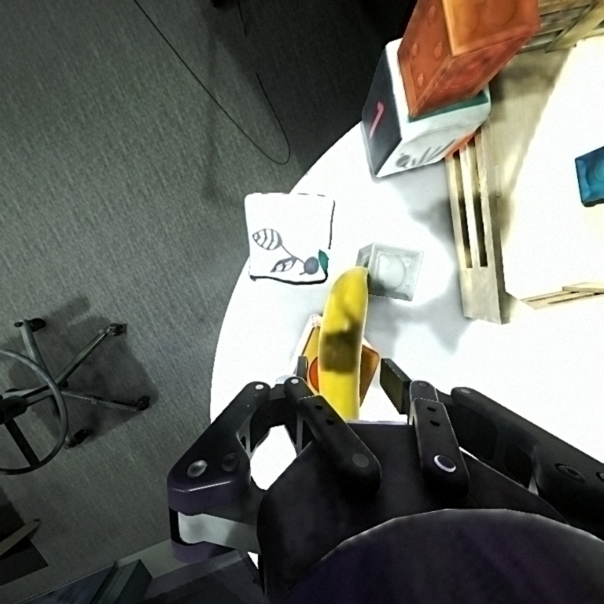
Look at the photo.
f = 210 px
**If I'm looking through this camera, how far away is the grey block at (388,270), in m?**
Around 0.222 m.

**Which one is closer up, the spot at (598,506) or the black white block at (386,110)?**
The spot at (598,506) is closest.

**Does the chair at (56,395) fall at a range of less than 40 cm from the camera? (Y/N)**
N.

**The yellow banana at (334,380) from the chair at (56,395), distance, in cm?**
roughly 112.7 cm

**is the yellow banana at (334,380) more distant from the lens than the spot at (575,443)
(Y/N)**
N.

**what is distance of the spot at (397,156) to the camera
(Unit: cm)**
21.1 cm from the camera.

